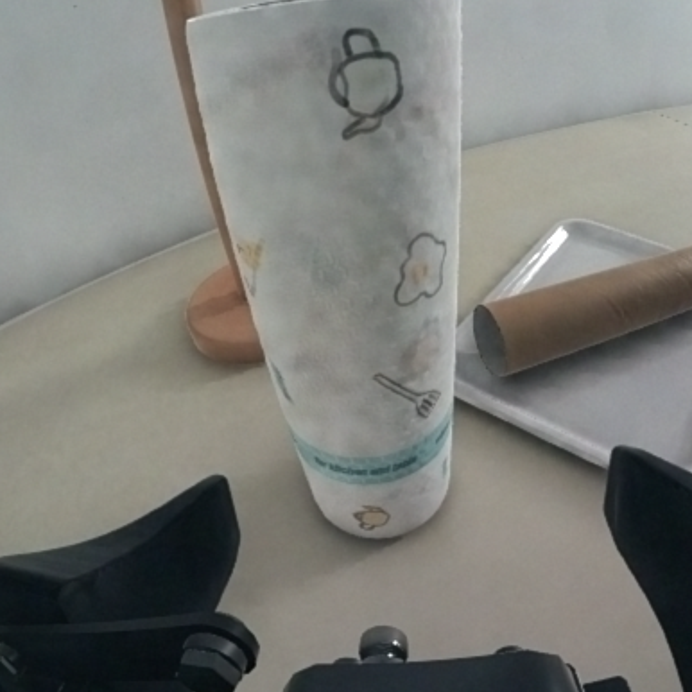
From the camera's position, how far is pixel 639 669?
0.556 ft

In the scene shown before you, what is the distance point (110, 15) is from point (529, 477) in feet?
1.721

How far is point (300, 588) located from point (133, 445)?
0.167 m

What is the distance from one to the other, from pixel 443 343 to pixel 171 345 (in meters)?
0.296

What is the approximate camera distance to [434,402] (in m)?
0.192

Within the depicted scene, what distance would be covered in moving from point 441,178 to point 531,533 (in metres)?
0.198

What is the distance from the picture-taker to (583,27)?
0.559 metres

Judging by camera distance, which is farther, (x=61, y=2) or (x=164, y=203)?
(x=164, y=203)

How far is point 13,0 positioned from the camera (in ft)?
1.001

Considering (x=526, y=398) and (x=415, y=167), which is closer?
(x=415, y=167)

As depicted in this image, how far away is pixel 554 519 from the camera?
241 mm

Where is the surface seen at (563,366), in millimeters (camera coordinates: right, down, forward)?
(150, 15, 315)

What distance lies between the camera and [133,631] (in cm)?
4.6

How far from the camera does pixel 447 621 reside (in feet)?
0.700

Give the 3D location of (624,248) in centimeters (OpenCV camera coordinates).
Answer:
(26.1, -9.2, 40.3)

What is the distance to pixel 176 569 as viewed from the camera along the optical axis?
91 mm

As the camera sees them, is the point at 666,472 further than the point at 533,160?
No

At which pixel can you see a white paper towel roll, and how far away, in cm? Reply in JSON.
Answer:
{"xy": [370, 144], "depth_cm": 11.4}
